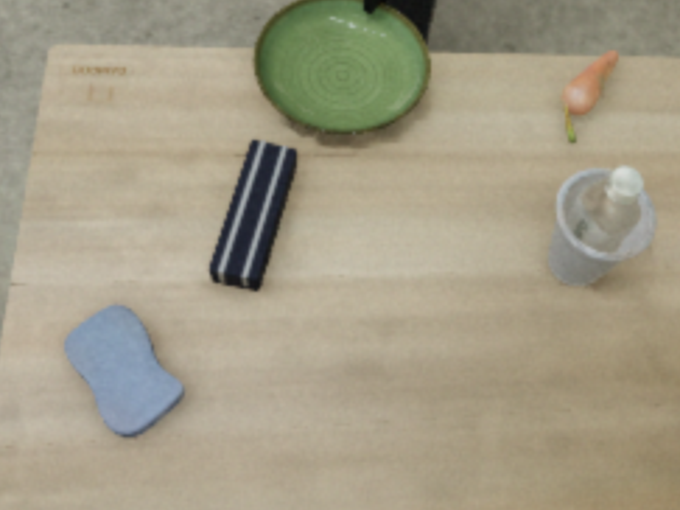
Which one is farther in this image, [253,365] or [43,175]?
[43,175]

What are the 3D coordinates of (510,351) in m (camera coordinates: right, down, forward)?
(0.179, 0.103, 0.933)

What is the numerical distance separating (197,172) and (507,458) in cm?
45.1

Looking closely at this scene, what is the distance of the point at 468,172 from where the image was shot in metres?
1.018

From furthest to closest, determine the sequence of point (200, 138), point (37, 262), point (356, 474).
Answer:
point (200, 138)
point (37, 262)
point (356, 474)

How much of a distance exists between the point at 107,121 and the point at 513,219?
18.18 inches

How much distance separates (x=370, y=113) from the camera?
3.388ft

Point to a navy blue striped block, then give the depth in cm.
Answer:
(261, 163), 97.6 cm

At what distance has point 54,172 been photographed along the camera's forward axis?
100.4cm

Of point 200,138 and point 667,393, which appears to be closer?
point 667,393

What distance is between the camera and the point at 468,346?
93.5 cm

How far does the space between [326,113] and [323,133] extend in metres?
0.023

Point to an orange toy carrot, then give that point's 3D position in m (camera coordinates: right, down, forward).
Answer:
(577, 96), at (0.280, -0.187, 1.020)

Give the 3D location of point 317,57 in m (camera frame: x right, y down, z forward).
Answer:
(-0.027, -0.235, 1.065)

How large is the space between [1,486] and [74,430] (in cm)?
7.2

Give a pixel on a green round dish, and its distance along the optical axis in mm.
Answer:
(359, 60), 1065 mm

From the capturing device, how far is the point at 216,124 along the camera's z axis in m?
1.033

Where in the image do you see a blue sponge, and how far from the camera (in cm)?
[96,357], 90.5 cm

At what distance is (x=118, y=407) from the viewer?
88.7 cm

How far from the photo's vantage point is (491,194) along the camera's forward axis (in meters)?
1.007

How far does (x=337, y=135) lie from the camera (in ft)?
3.385
